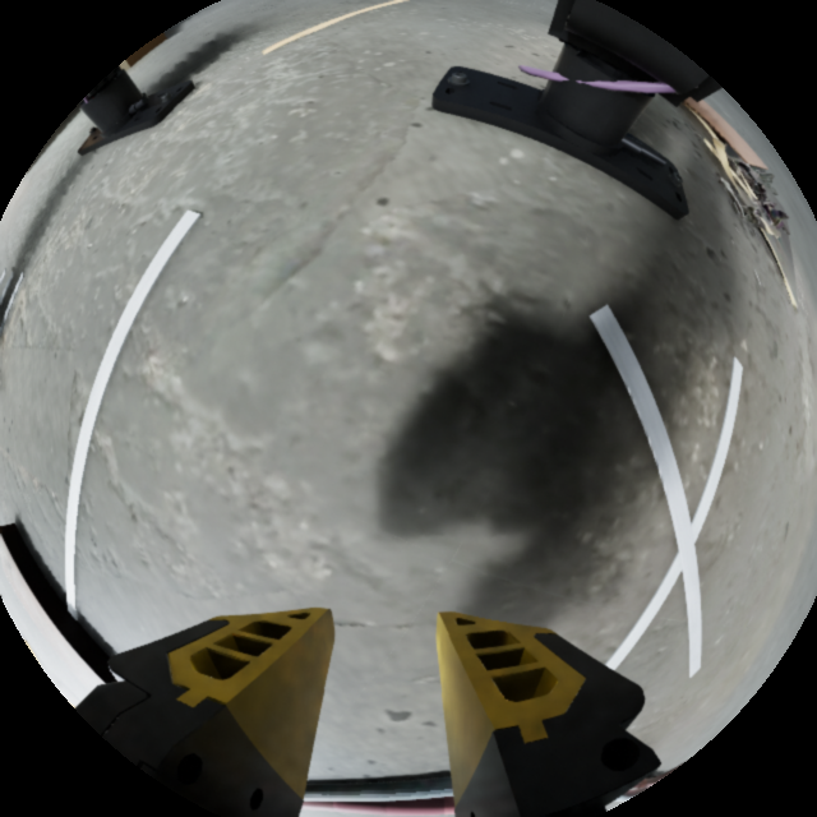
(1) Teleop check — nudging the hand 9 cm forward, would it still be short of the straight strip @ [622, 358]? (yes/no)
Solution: No
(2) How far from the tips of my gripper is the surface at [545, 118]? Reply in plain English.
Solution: The surface at [545, 118] is 27.4 cm away.
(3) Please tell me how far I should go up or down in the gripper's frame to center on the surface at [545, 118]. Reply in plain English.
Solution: For the arm to point straight at the surface at [545, 118], its up/down shift in the tool frame is 25.2 cm up.
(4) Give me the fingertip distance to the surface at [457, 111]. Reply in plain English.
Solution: Around 26.6 cm to the surface at [457, 111].
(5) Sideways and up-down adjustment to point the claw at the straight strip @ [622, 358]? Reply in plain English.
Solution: The move is 11.0 cm to the right and 9.2 cm up.
